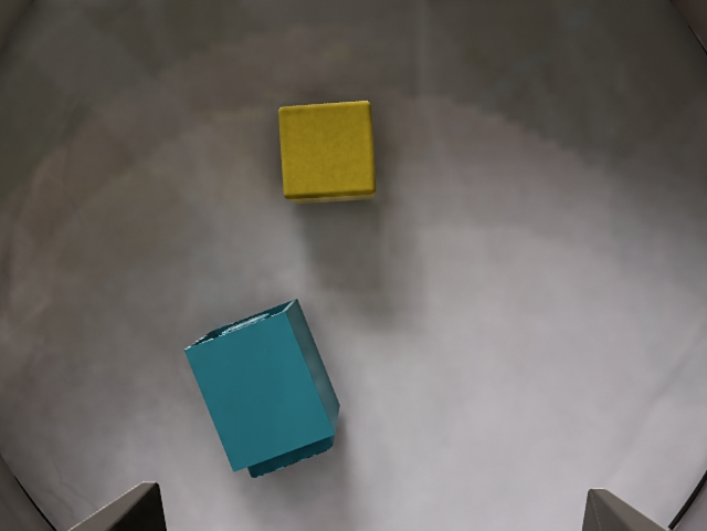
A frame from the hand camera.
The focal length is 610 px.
Q1. How far does the camera sit from the small yellow toy block seen at 322,141? In inches, please.
A1. approximately 7.1 inches

Q2. Estimate the true distance between the spot at pixel 549,331 and the small yellow toy block seen at 322,141. In inches, please.
A2. approximately 3.8 inches

Q3. Find the distance between the spot at pixel 403,324 and the camera. In inches, please.
A3. approximately 8.1 inches

Q4. How far is the blue toy brick seen at 238,371 from where the picture was taken? In inches, please.
A4. approximately 7.0 inches

Q5. The spot at pixel 442,52 closer than 16 inches to the lens? Yes or no?
A5. yes

Q6. In this picture, how far from the camera is the spot at pixel 28,451? In inches, please.
A6. approximately 8.4 inches

Q7. What's the camera's distance to the spot at pixel 549,331? In inches, please.
A7. approximately 8.0 inches

Q8. Find the distance between the spot at pixel 514,448 and the camera. In inches, please.
A8. approximately 8.1 inches

